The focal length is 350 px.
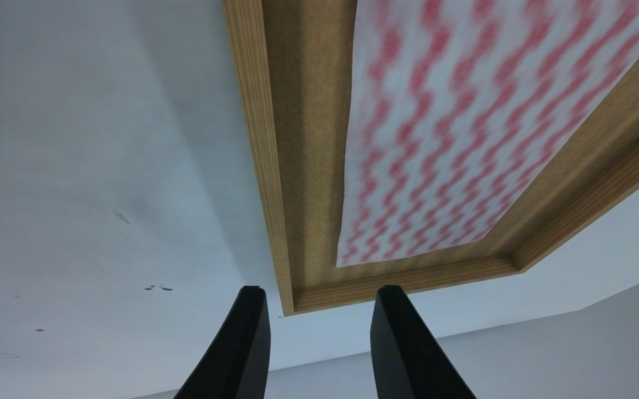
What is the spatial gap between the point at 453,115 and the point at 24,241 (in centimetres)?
20.1

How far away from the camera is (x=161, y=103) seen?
117 mm

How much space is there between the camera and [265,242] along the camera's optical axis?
0.214 meters

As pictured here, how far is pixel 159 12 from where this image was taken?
0.094m

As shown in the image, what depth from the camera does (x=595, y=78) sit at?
131 millimetres

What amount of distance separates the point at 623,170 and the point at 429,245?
11.2 cm

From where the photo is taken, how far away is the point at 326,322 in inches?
15.86

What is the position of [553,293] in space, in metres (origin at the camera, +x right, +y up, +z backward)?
(0.345, -0.140, -0.518)

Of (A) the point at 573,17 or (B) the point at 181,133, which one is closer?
(A) the point at 573,17

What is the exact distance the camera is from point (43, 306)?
0.753 feet

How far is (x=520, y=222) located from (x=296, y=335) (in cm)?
29.2

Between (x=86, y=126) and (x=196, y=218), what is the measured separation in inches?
2.77

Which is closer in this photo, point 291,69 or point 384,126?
point 291,69

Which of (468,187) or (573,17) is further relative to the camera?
(468,187)

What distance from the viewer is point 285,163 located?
5.62 inches

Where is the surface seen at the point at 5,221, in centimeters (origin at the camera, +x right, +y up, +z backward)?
(-13.6, -0.9, -15.2)

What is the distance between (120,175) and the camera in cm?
14.2
